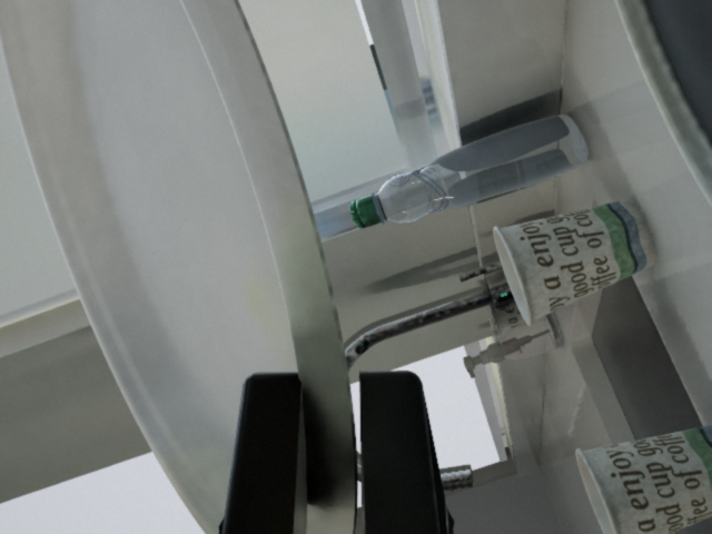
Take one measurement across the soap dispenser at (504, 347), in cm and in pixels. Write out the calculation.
Physical size: about 17.2 cm
Edge pixels: (464, 361), (559, 329)
Apparent size = sqrt((559 - 464)^2 + (361 - 329)^2) = 100 px
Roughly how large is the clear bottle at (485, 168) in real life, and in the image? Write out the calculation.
Physical size: about 22.9 cm
Edge pixels: (350, 213), (582, 136)
Apparent size = sqrt((582 - 350)^2 + (213 - 136)^2) = 244 px
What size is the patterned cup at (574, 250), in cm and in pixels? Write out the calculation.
Physical size: about 13.3 cm
Edge pixels: (506, 278), (646, 222)
Apparent size = sqrt((646 - 506)^2 + (278 - 222)^2) = 151 px
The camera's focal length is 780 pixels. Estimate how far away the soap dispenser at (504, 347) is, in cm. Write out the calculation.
Depth = focal length * physical size / apparent size = 780 * 17.2 / 100 = 134.2 cm
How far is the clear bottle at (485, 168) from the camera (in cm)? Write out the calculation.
Depth = focal length * physical size / apparent size = 780 * 22.9 / 244 = 73.2 cm
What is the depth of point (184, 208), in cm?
14.9
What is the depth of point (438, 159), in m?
0.752
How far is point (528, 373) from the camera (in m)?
1.773
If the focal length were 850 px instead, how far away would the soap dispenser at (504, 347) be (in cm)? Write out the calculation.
Depth = focal length * physical size / apparent size = 850 * 17.2 / 100 = 146.2 cm
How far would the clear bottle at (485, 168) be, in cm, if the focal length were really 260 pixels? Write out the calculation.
Depth = focal length * physical size / apparent size = 260 * 22.9 / 244 = 24.4 cm
